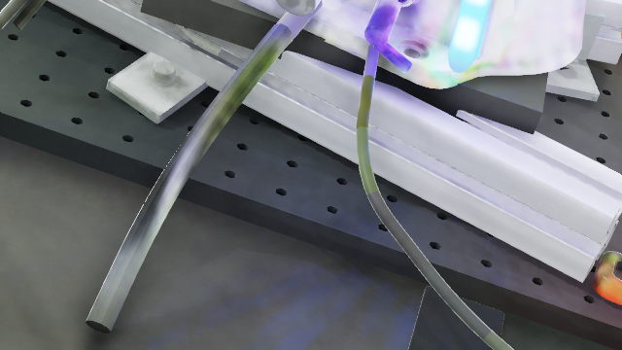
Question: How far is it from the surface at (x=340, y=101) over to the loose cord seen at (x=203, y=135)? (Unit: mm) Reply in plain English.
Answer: Estimated: 100 mm.

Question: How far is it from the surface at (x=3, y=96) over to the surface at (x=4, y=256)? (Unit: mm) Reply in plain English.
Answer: Estimated: 102 mm.

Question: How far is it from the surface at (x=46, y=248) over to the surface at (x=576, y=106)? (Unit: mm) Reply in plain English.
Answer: Estimated: 339 mm.

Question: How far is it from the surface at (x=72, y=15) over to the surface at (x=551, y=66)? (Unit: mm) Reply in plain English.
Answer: Estimated: 247 mm.

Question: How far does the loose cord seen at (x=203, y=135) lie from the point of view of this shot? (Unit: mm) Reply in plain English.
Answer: It's roughly 681 mm from the lens.

